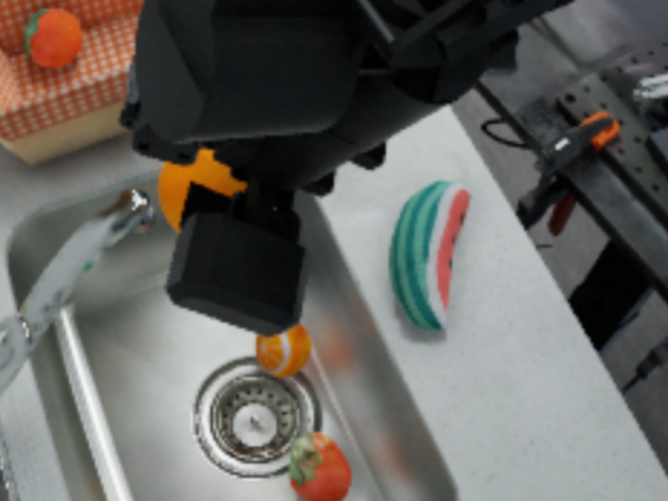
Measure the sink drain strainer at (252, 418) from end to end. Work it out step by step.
Physical span ≈ 8.3 cm
Edge pixels: (210, 418), (299, 418)
Span in pixels = 299 - 210 = 89 px
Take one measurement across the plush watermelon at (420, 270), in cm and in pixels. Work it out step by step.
Physical span ≈ 11.7 cm
Edge pixels: (410, 322), (438, 181)
Span in pixels = √((438 - 410)² + (322 - 181)²) = 144 px
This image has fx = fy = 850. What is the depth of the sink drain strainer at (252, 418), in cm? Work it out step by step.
Distance from the camera = focal length · physical span / span in pixels = 850 · 8.3 / 89 = 79.3 cm
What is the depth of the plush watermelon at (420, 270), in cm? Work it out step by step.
Distance from the camera = focal length · physical span / span in pixels = 850 · 11.7 / 144 = 69.1 cm
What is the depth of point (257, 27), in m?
0.268
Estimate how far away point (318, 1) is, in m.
0.278
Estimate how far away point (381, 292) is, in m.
0.665
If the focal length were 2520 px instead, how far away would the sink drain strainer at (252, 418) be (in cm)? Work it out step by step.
Distance from the camera = focal length · physical span / span in pixels = 2520 · 8.3 / 89 = 235.0 cm
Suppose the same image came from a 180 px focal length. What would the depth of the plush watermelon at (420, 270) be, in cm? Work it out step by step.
Distance from the camera = focal length · physical span / span in pixels = 180 · 11.7 / 144 = 14.6 cm
